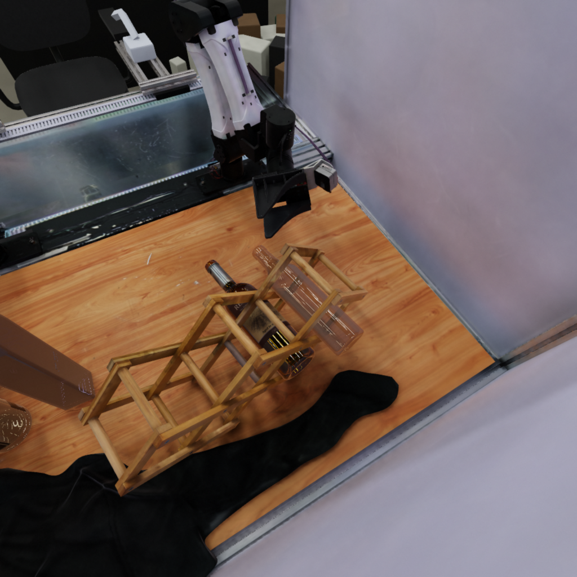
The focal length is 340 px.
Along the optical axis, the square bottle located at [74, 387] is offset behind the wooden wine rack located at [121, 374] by 142 mm.
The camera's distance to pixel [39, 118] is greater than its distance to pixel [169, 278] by 273 mm.
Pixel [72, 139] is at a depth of 1028 mm.
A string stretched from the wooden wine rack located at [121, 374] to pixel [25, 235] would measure 621 mm.
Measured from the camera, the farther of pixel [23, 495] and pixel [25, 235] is pixel [25, 235].
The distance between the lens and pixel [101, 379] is 674 mm.
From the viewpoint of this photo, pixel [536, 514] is 129 mm away.
